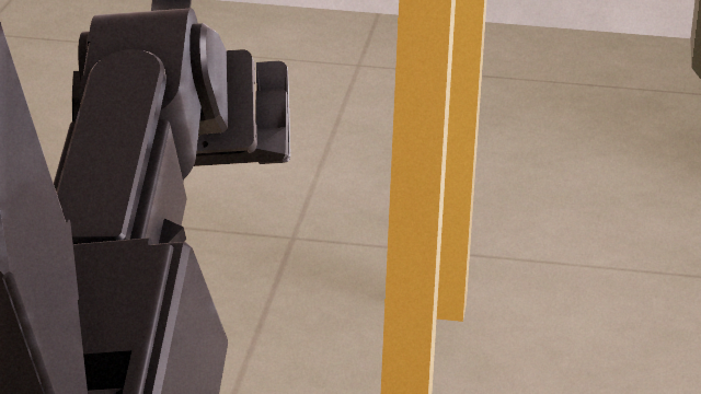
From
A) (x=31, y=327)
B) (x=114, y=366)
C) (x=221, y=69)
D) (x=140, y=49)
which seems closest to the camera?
(x=31, y=327)

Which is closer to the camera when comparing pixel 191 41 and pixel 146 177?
pixel 146 177

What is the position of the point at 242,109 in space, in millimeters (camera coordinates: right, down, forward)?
(-67, -54, 1222)

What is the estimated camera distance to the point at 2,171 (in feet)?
2.620

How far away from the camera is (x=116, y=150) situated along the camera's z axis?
103.7 centimetres

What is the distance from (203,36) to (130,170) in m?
0.137

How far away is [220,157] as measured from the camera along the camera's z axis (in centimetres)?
123.6

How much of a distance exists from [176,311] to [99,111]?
6.45 inches

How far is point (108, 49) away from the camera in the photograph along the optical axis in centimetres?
111.6

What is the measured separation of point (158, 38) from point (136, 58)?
3.3 centimetres

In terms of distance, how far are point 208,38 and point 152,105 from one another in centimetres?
9.7

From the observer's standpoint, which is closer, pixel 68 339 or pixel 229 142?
pixel 68 339

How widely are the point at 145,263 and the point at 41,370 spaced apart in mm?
149

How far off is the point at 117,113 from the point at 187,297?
142 mm

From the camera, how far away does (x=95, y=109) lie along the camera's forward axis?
1.062 m

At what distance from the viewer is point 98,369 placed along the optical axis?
0.937 meters

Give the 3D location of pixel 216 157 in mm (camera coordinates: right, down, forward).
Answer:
(-85, -25, 1235)

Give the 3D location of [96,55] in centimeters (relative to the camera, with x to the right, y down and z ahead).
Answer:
(-14.5, -8.1, 111.4)

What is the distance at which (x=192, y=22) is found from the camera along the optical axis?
45.11 inches

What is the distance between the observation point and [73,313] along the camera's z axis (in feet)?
2.835

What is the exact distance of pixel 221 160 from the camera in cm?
123.9

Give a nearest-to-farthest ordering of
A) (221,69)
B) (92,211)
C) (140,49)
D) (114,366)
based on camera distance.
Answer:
(114,366) → (92,211) → (140,49) → (221,69)
